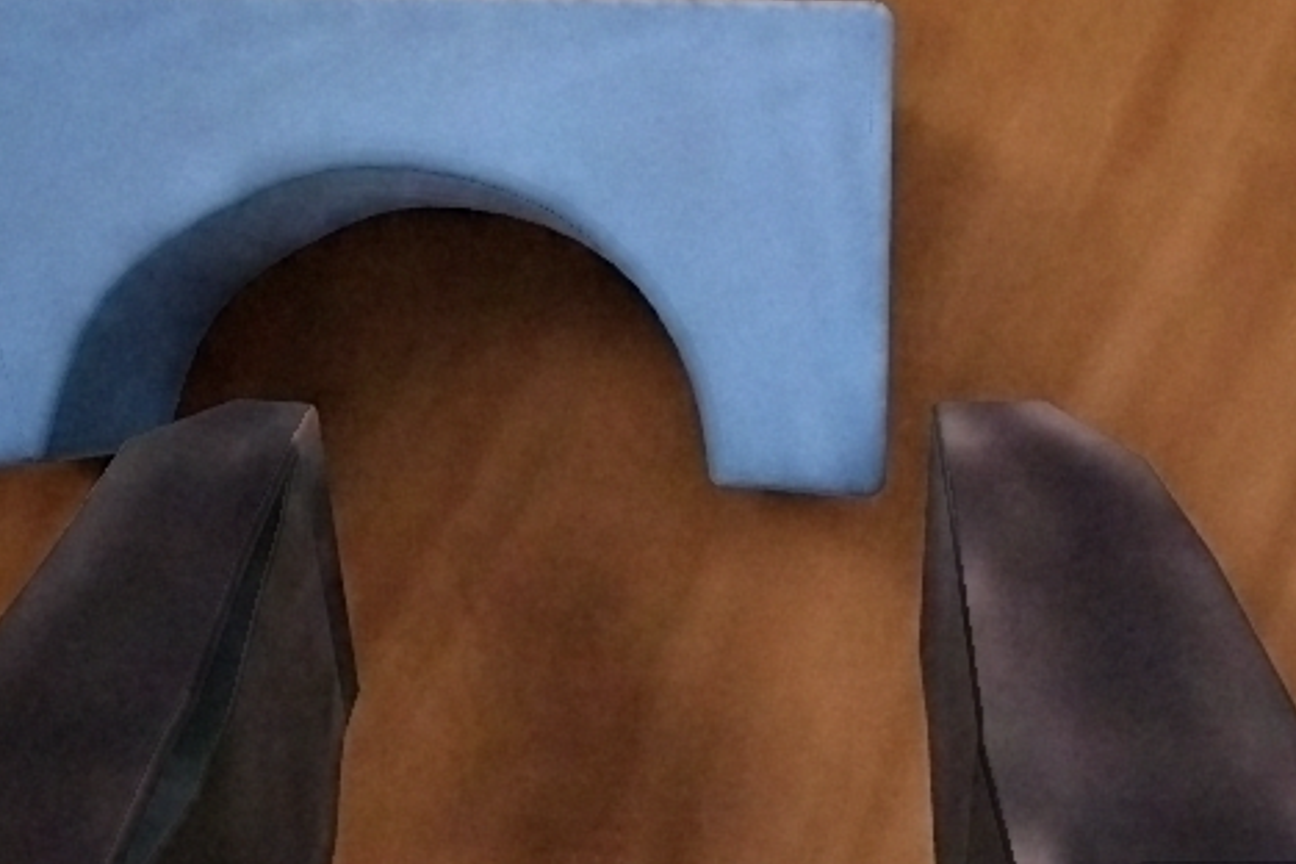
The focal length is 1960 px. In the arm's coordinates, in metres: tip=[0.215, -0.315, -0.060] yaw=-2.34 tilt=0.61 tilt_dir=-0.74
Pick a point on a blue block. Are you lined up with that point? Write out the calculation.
Blue block: at (56, 220)
Going straight down, the gripper lands at: (668, 503)
Error right in the picture ≈ -0.036 m
Error up in the picture ≈ 0.020 m
Picture right, in the arm's axes = (cos(yaw), sin(yaw)) = (cos(-2.34), sin(-2.34)) = (-0.696, -0.718)
Picture up, in the arm's axes = (-sin(yaw), cos(yaw)) = (0.718, -0.696)
Move = error right · picture right + error up · picture up = -0.036 · (-0.696, -0.718) + 0.020 · (0.718, -0.696) = (0.039, 0.012) m
Goal = tip + move = (0.215, -0.315) + (0.039, 0.012) = (0.254, -0.303) m
Length of the move = √(0.039² + 0.012²) = 0.041 m
Lined up (within 0.02 m)? 0.041 ≥ 0.02, so no
